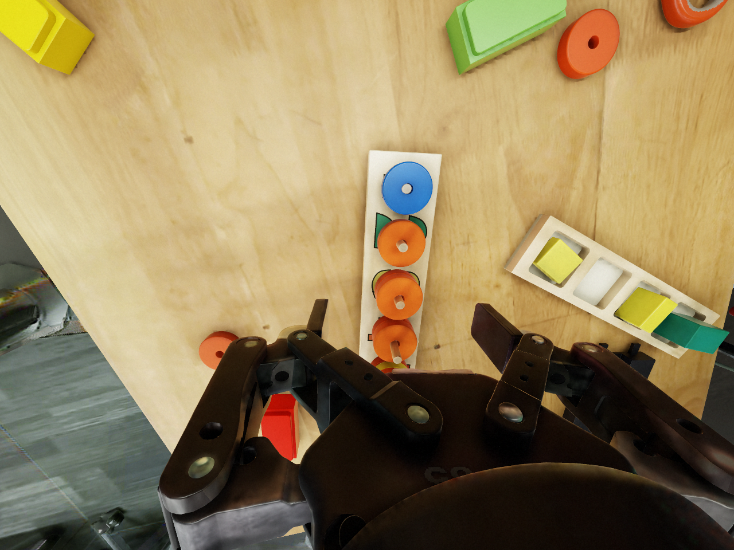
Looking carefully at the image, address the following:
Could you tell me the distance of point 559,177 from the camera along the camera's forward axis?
0.730 ft

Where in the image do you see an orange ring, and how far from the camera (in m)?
(385, 243), 0.208 m

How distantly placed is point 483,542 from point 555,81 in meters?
0.270

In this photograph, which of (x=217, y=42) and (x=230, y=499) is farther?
(x=217, y=42)

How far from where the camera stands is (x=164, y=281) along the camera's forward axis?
0.230m

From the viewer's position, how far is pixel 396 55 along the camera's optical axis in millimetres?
188

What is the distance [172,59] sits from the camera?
0.594 feet

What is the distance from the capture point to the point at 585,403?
0.347 feet

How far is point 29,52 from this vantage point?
0.524 ft

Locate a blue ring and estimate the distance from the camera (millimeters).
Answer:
(390,186), 195 millimeters

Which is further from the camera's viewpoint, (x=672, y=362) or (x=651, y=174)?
(x=672, y=362)

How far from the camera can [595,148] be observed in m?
0.217

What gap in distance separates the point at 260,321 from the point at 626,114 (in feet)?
1.115

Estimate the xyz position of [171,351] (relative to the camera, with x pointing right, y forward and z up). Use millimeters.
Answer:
(-179, 252, -70)

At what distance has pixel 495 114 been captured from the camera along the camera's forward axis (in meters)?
0.204

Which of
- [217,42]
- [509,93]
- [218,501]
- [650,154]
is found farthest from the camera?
[650,154]

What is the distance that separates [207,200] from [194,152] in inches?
1.34

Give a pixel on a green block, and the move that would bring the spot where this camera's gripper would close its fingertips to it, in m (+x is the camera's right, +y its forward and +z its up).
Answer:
(705, 336), offset (0.276, 0.067, -0.034)

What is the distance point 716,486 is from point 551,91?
23.5cm

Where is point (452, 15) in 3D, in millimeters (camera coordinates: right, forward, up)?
(53, 173, 163)
